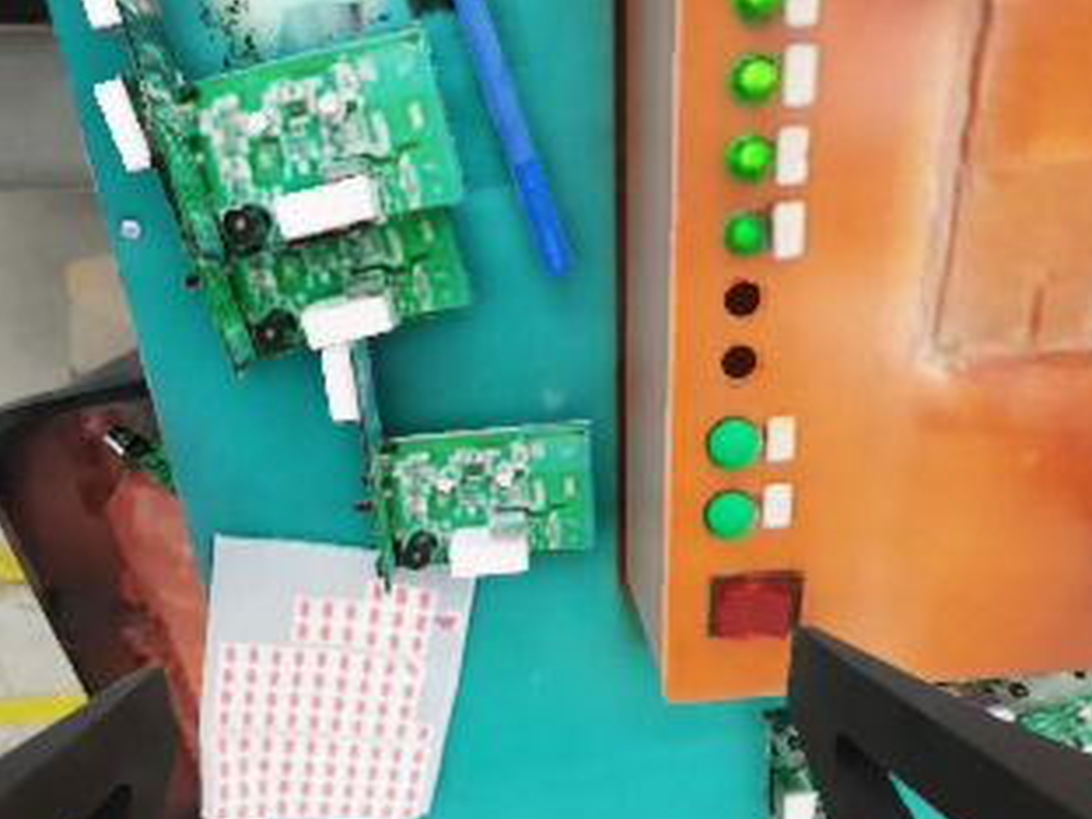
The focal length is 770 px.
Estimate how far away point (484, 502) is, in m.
0.309
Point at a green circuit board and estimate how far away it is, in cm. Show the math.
Position in the image: (523, 477)
Opposite edges: (360, 470), (591, 423)
Apparent size = sqrt((591 - 360)^2 + (470 - 423)^2) = 236 px
Real size: about 9.0 cm
Depth = focal length * real size / apparent size = 770 * 9.0 / 236 = 29.4 cm
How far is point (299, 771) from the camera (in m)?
0.363
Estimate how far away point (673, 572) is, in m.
0.251
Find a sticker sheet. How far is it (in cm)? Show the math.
Position in the image: (327, 698)
Opposite edges: (203, 675), (443, 707)
Apparent size = sqrt((443 - 203)^2 + (707 - 675)^2) = 242 px
Real size: about 10.8 cm
Depth = focal length * real size / apparent size = 770 * 10.8 / 242 = 34.4 cm
